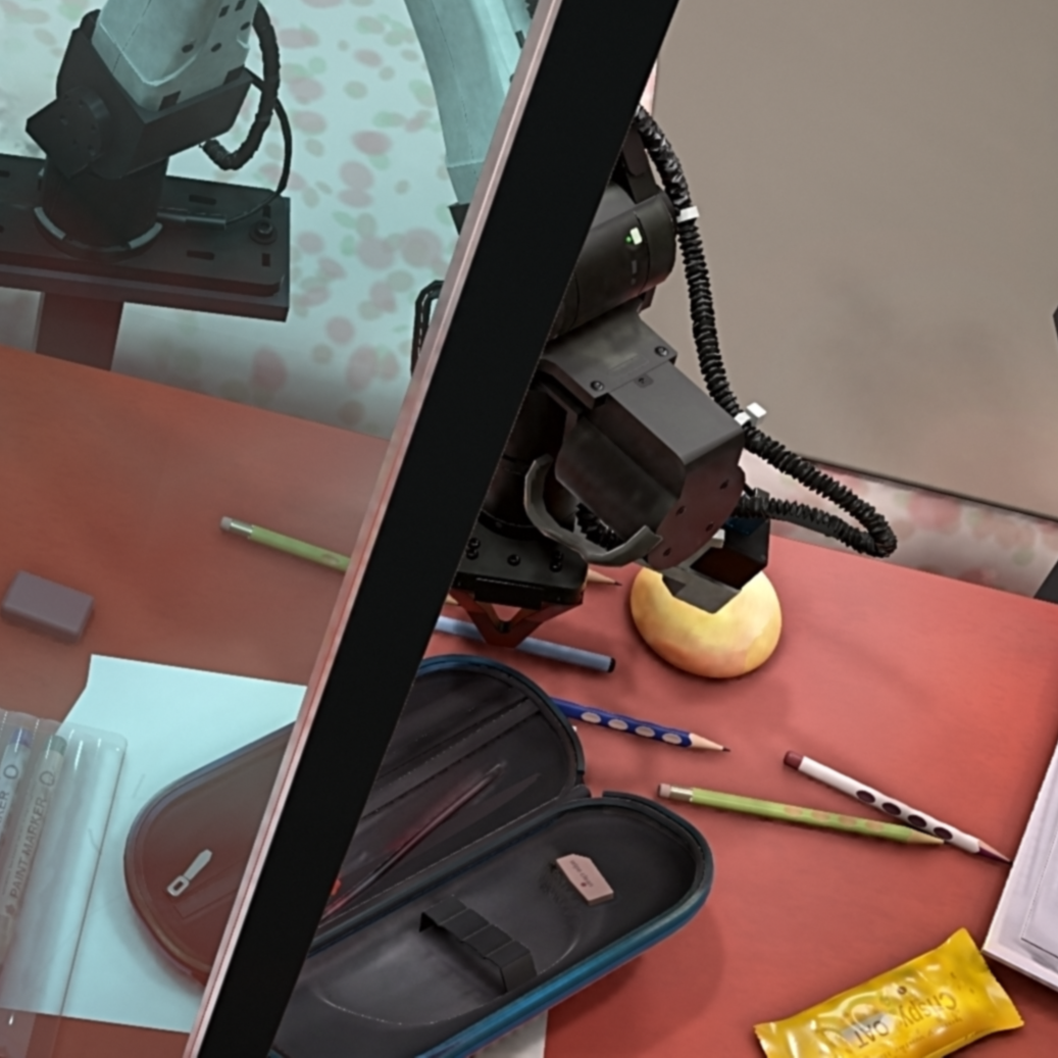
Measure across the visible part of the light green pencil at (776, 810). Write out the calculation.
Real size ~ 14.5 cm
Edges: (657, 789), (948, 842)
Apparent size = sqrt((948 - 657)**2 + (842 - 789)**2) = 296 px
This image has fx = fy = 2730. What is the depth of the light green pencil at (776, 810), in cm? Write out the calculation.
Distance from the camera = focal length * real size / apparent size = 2730 * 14.5 / 296 = 133.7 cm
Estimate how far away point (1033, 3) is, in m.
2.27
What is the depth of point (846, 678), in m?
1.37
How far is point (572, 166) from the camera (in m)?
0.60
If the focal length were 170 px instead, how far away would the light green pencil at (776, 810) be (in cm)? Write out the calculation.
Distance from the camera = focal length * real size / apparent size = 170 * 14.5 / 296 = 8.3 cm
